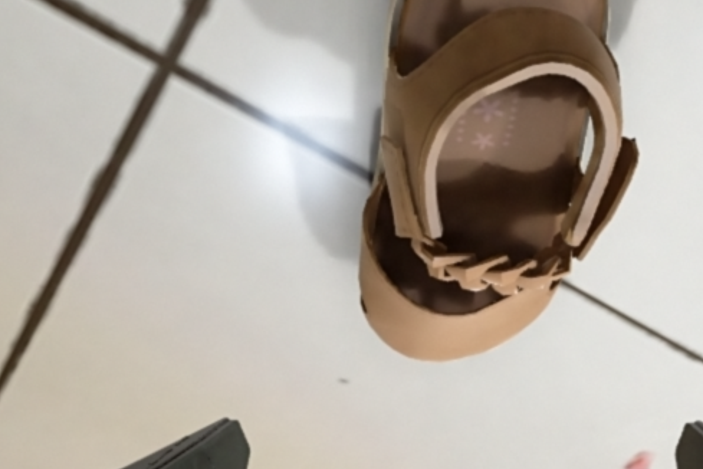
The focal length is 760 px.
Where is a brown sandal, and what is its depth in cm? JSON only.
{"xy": [467, 161], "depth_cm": 22.9}
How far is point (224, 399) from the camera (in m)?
0.33
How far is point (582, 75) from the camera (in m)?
0.15
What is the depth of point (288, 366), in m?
0.32
